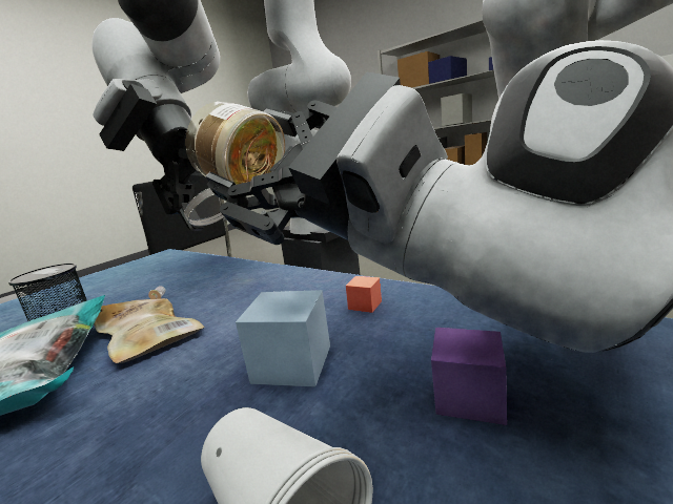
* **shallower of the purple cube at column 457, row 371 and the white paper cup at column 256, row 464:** The white paper cup.
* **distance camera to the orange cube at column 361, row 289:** 46.6cm.
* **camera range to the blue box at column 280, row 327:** 32.3cm.
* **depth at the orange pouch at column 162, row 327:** 45.4cm.
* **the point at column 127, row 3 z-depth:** 43.1cm.
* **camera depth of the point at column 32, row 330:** 43.6cm.
